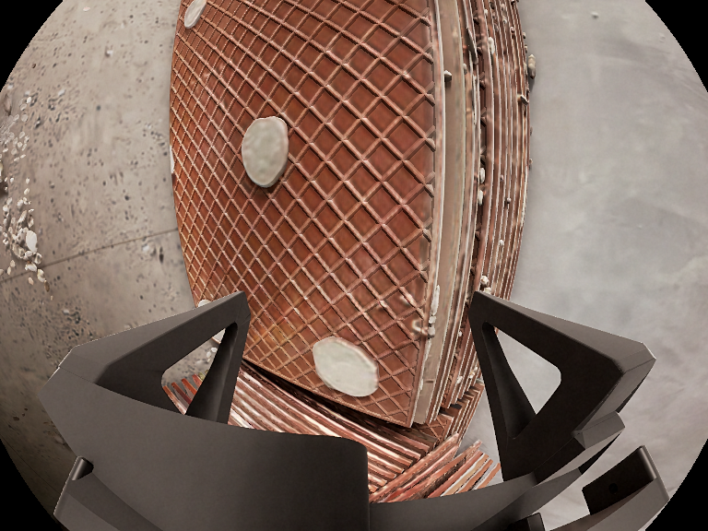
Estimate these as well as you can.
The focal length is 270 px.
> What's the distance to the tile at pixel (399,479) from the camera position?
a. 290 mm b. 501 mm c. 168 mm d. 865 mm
c. 168 mm
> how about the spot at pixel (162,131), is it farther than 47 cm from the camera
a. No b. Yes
a. No
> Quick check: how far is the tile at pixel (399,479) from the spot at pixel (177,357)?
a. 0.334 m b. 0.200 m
b. 0.200 m
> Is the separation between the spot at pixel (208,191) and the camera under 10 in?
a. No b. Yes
b. Yes
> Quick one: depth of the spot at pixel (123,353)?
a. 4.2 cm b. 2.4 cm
a. 4.2 cm
